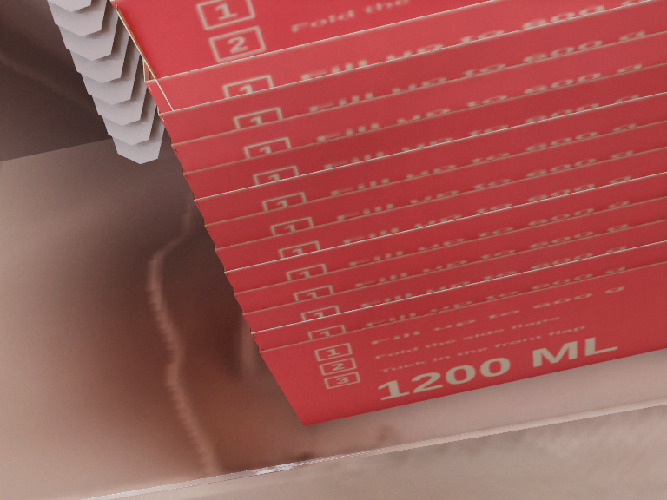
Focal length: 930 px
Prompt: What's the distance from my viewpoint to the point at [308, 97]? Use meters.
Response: About 0.275 m.

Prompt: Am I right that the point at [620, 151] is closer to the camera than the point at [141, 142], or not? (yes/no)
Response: Yes.

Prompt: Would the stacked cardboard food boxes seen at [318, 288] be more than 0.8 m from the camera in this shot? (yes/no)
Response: No.

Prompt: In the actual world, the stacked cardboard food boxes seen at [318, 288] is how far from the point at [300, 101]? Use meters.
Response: About 0.087 m.

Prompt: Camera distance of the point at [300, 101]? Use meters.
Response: About 0.276 m.

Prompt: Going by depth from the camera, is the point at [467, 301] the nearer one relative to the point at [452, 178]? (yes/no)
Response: No.

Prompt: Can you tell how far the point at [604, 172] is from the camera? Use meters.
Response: About 0.314 m.

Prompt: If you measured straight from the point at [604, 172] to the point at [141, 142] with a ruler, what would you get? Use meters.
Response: About 0.219 m.

